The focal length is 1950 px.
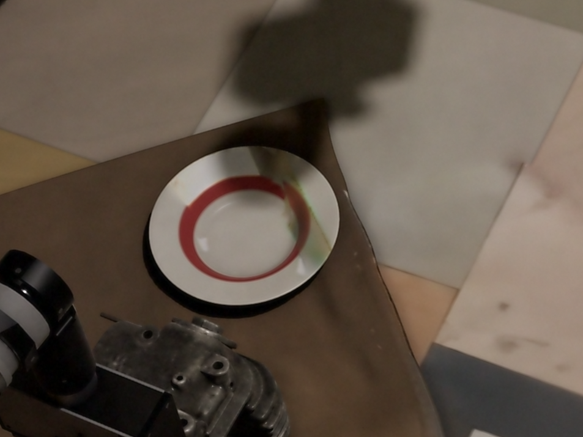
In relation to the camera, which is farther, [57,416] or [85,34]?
[85,34]

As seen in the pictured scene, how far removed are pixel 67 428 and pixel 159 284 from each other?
343 millimetres

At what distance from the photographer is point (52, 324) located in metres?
1.293

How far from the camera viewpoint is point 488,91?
1825 mm

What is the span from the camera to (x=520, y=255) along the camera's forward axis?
1718 millimetres

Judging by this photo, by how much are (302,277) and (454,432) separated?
0.623 ft

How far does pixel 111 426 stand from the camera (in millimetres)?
1370

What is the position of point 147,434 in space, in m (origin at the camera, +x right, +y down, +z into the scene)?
(-0.101, 0.151, 1.363)

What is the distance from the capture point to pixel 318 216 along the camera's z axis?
5.666 ft

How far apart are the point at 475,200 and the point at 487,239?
43 mm

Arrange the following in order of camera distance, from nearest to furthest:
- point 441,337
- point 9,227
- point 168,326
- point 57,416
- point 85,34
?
point 57,416, point 168,326, point 441,337, point 9,227, point 85,34

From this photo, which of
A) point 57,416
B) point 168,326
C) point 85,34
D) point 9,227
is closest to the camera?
point 57,416

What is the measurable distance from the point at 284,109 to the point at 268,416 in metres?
0.362

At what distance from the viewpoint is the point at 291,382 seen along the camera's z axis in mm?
1656

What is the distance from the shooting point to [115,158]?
5.977 ft

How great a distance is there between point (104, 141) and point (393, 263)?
0.311 m

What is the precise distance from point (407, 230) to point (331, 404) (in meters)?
0.190

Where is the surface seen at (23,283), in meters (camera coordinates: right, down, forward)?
(-0.174, 0.042, 1.264)

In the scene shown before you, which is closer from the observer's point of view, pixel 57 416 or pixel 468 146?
pixel 57 416

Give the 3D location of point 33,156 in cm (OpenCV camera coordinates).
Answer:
(-24.3, -5.8, 184.0)

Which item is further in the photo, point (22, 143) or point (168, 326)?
point (22, 143)

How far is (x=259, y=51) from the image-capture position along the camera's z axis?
6.178 feet

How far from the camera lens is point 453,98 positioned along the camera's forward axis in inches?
71.84
